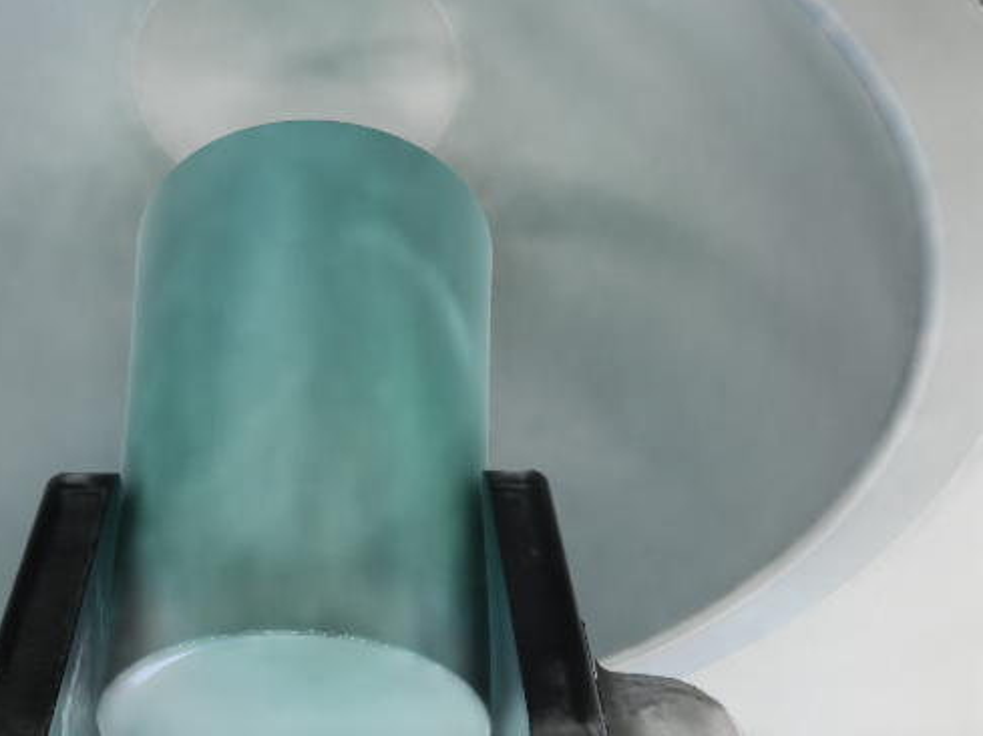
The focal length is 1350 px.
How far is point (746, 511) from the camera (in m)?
0.18
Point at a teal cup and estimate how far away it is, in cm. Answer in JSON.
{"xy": [304, 560], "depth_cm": 12.4}
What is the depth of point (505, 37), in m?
0.19
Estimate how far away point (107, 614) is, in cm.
13.6
